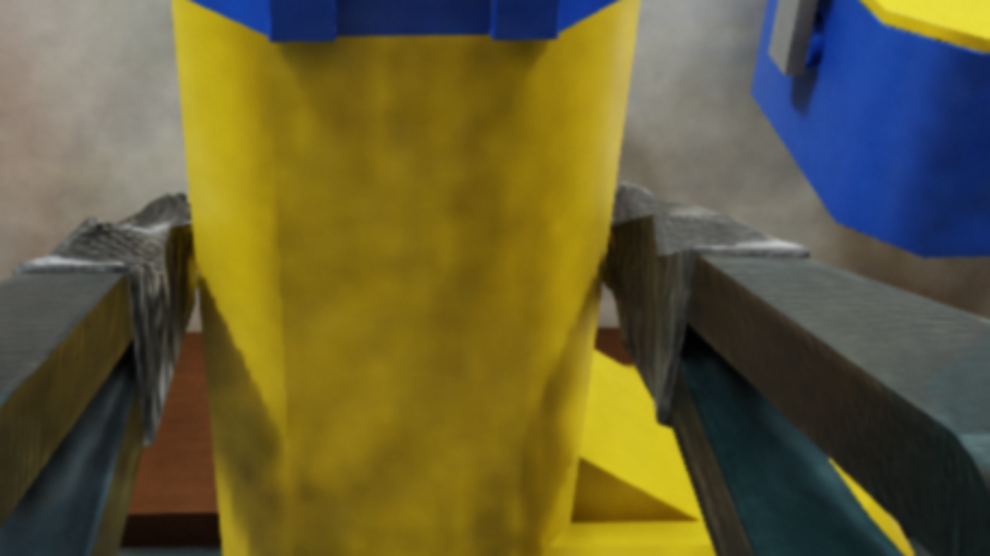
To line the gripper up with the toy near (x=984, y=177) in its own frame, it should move 108 mm right and 25 mm down.
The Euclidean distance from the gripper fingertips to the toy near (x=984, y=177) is 120 mm.
